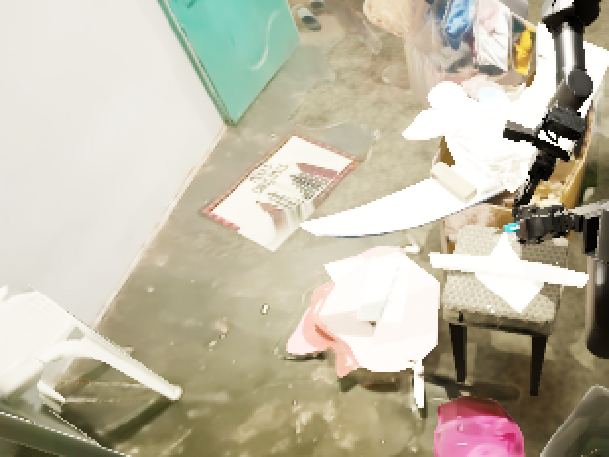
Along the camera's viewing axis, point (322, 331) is 1.80m out.
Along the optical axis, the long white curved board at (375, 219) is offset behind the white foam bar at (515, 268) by 0.29m.
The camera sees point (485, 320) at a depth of 1.20m.
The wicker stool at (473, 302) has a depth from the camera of 1.22m.
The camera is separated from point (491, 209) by 1.46m.
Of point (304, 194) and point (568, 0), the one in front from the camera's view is point (568, 0).
